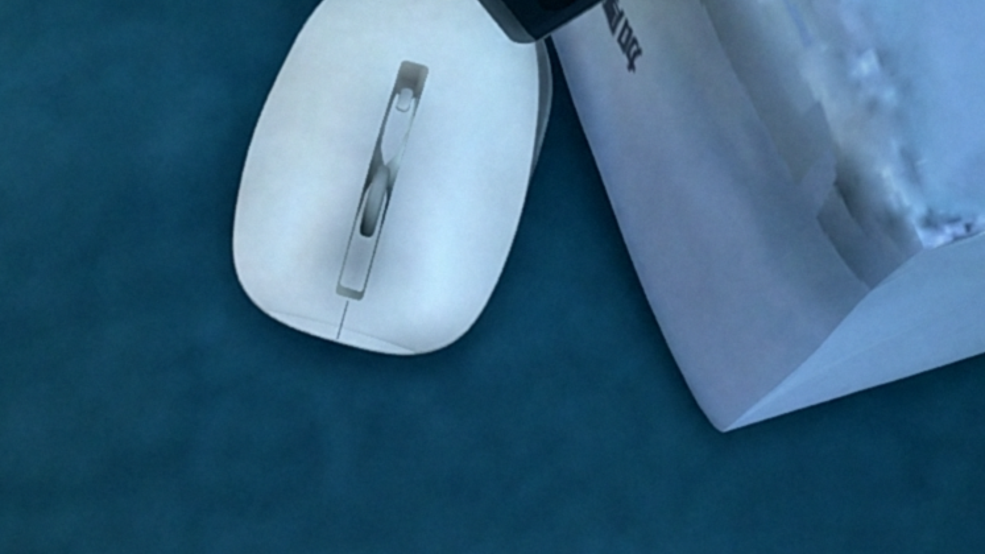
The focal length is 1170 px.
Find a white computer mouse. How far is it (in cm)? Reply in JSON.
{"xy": [383, 148], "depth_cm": 23.7}
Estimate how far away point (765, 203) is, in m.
0.197
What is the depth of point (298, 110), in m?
0.244
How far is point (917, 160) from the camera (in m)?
0.165
